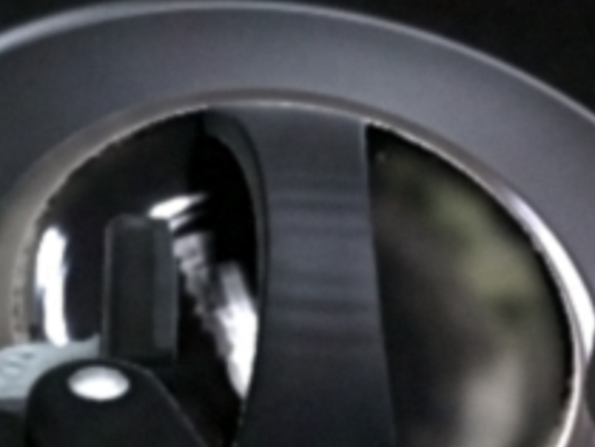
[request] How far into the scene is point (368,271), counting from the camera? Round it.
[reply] About 19cm from the camera.
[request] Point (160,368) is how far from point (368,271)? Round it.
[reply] roughly 6cm
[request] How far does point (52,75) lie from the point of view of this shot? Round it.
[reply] 25cm, roughly.
